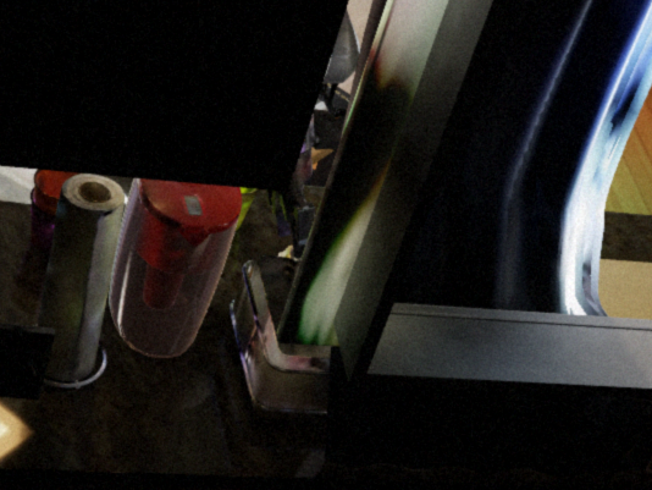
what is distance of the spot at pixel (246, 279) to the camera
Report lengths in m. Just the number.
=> 2.42
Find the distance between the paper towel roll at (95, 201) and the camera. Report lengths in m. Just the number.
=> 2.19
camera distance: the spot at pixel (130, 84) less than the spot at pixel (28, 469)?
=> Yes
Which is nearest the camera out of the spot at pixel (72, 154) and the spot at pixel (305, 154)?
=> spot at pixel (72, 154)
